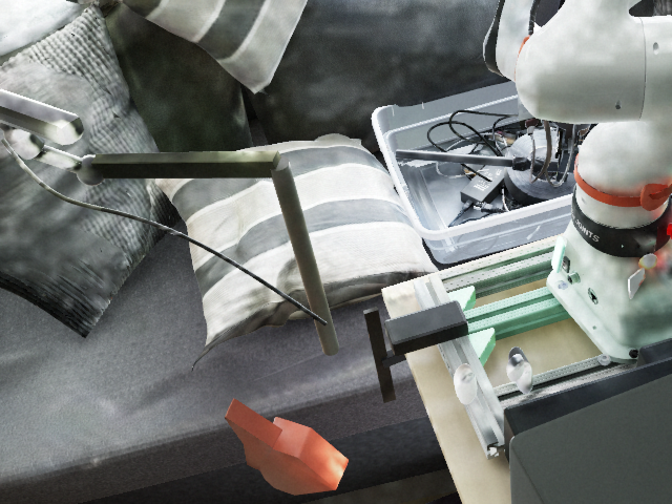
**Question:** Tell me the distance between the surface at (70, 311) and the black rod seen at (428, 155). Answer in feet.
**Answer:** 2.4 ft

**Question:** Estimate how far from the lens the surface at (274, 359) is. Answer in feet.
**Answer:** 5.2 ft

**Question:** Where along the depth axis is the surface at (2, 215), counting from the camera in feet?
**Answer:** 5.1 ft

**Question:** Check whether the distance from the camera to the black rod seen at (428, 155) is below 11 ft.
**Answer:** yes

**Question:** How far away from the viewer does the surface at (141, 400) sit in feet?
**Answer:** 5.2 ft

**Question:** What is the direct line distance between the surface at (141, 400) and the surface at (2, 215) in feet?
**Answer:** 1.4 ft

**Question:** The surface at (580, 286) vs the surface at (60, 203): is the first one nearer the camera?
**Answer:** yes

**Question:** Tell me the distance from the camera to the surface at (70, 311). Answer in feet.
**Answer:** 5.4 ft

